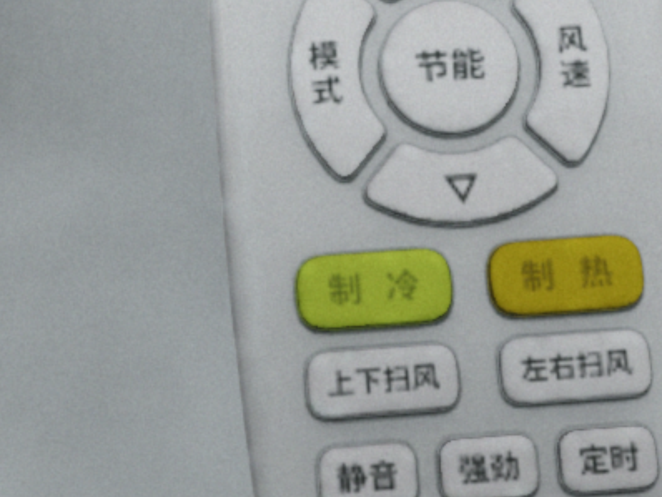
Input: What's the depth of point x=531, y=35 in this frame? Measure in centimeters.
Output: Looks like 11.2 cm.
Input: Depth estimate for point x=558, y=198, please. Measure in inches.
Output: The depth is 4.3 in.
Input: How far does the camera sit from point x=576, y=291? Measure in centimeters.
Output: The camera is 10.6 cm from point x=576, y=291.
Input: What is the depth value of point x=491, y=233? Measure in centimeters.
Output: About 10.8 cm from the camera.
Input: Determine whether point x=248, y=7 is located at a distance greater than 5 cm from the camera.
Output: Yes.
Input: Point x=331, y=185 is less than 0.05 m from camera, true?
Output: No.
